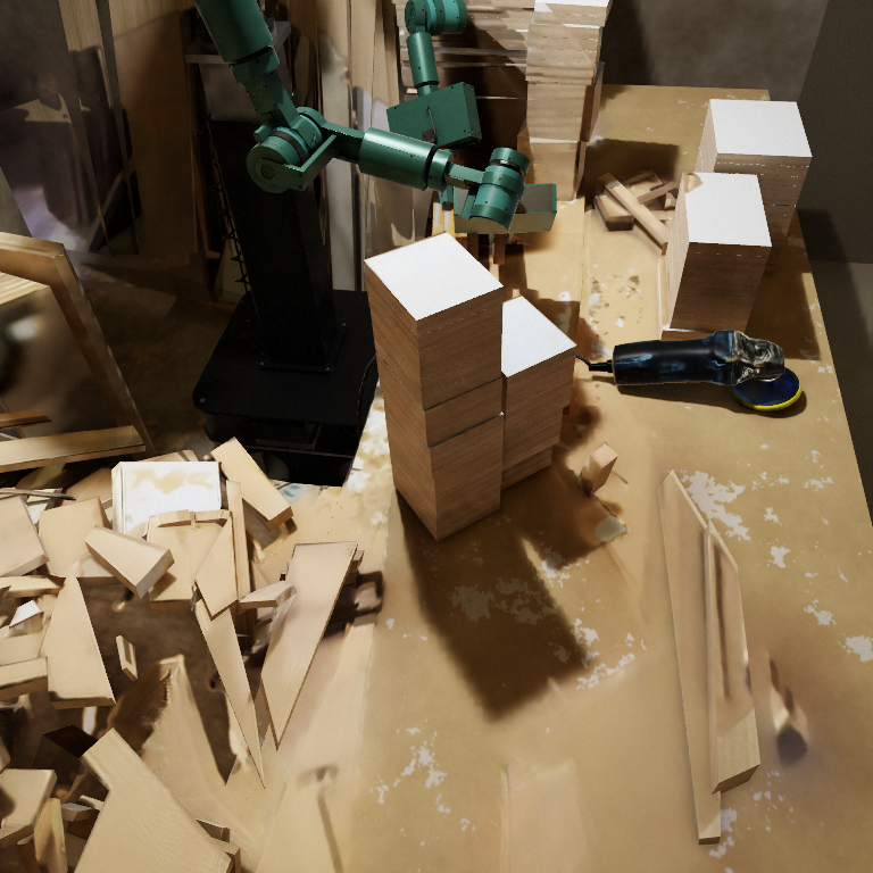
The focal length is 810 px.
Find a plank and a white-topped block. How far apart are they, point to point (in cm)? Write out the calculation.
Plank: at (726, 649), depth ≈ 92.6 cm
White-topped block: at (732, 204), depth ≈ 126.6 cm
Offset across the image ≈ 62.3 cm
Depth offset = 126.6 - 92.6 = 34.0 cm
Total distance = √(offset across the image² + depth offset²) = √(62.3² + 34.0²) = 71.0 cm
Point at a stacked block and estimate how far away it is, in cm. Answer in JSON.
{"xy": [706, 318], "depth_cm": 130.2}
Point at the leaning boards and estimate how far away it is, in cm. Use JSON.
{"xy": [93, 117], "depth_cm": 257.2}
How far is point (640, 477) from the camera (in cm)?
116.3
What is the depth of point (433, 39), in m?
1.627
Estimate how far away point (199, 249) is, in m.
2.721
